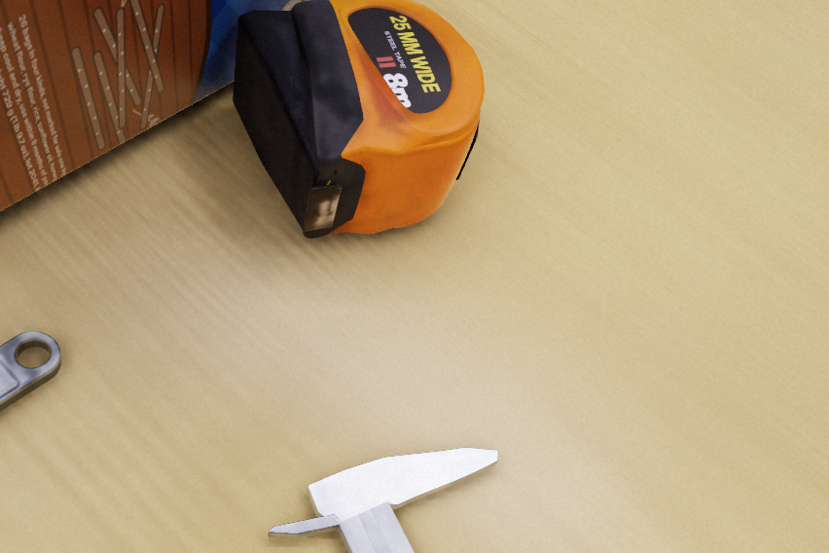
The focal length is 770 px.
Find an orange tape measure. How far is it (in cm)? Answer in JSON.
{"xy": [367, 139], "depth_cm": 24.3}
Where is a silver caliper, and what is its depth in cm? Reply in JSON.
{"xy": [346, 505], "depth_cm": 21.4}
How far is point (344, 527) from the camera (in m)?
0.210
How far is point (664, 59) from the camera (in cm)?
40.3
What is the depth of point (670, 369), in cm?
27.9
